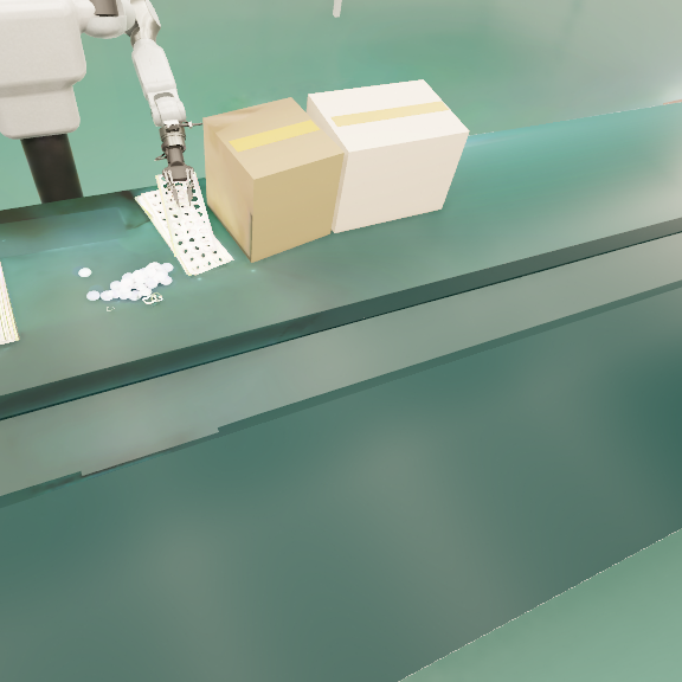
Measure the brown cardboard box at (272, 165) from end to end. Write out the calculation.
True size ≈ 40.2 cm
Edge pixels: (258, 105), (292, 247)
Size in pixels = √((292 - 258)² + (247 - 105)²) = 146 px
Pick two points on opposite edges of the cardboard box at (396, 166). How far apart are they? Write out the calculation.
True size ≈ 40.4 cm
Edge pixels: (379, 85), (408, 216)
Size in pixels = √((408 - 379)² + (216 - 85)²) = 134 px
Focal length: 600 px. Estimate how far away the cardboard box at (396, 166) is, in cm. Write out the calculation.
Distance = focal length · true size / size in pixels = 600 · 40.4 / 134 = 180.9 cm
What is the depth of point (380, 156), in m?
1.675
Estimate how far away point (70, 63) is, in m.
1.541
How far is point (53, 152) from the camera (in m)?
1.748
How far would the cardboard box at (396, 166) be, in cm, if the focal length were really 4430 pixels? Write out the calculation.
Distance = focal length · true size / size in pixels = 4430 · 40.4 / 134 = 1335.6 cm
